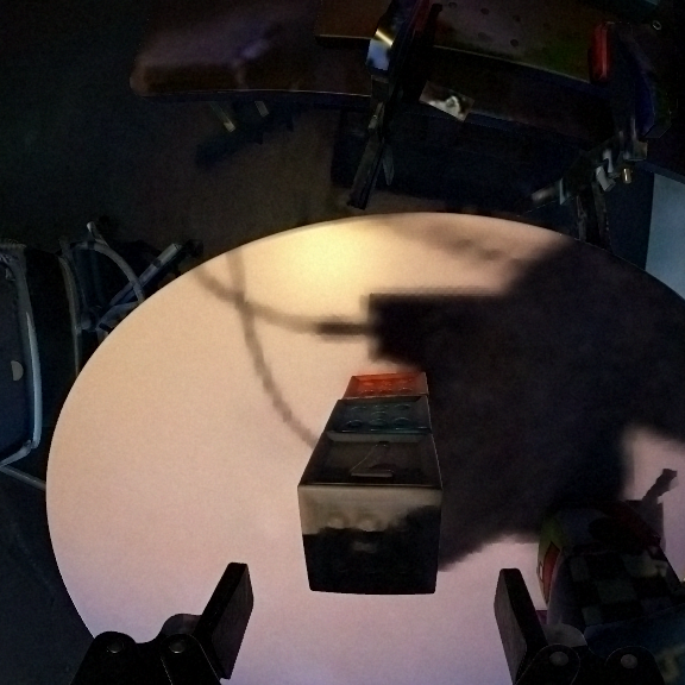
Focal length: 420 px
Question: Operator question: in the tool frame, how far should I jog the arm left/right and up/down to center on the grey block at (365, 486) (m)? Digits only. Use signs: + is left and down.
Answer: 0.003, -0.027

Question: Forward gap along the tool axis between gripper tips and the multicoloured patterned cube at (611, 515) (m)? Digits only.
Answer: 0.143

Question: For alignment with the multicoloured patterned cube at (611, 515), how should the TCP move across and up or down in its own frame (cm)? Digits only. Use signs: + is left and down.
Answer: -18.6, 9.0

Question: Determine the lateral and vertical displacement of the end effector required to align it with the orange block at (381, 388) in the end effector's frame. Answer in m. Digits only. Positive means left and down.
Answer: 0.002, -0.025

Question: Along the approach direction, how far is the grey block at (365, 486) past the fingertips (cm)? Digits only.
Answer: 1.3

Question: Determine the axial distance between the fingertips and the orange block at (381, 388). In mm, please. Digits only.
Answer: 144

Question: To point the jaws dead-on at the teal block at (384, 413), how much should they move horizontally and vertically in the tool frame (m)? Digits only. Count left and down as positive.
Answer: -0.002, -0.026

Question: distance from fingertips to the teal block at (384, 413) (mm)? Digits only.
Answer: 97

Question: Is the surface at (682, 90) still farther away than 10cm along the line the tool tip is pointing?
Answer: yes

